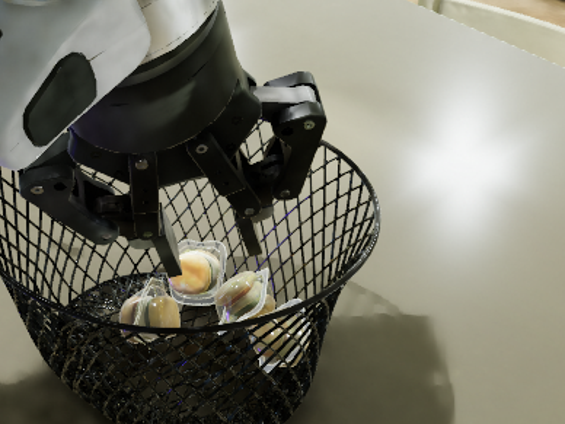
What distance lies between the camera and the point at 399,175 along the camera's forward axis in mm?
721

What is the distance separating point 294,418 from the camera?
0.55 metres

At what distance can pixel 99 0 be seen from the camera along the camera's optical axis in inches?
13.21

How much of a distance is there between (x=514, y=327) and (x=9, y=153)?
0.36 metres

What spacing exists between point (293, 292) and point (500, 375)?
0.422 ft

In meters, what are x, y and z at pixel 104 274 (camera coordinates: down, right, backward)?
(0.037, -0.106, -0.629)

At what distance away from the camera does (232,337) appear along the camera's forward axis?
1.939 feet

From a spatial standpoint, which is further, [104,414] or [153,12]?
[104,414]

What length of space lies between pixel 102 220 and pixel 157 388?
116 mm

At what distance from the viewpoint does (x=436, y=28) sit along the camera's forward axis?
893mm

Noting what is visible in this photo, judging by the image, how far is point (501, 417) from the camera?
21.72 inches

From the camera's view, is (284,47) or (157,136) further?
(284,47)

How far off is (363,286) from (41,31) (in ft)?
1.09

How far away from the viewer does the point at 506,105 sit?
0.80m

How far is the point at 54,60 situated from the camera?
0.33 m

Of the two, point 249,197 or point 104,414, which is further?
point 104,414

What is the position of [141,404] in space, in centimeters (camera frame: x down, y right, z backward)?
(9.9, -7.3, -54.5)
